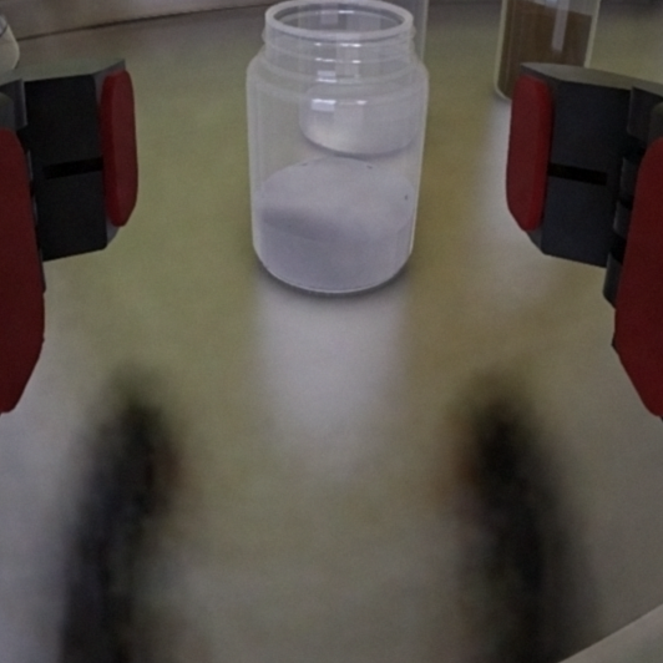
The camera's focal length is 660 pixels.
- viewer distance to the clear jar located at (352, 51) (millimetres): 153
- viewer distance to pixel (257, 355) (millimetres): 180
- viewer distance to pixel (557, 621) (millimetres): 124
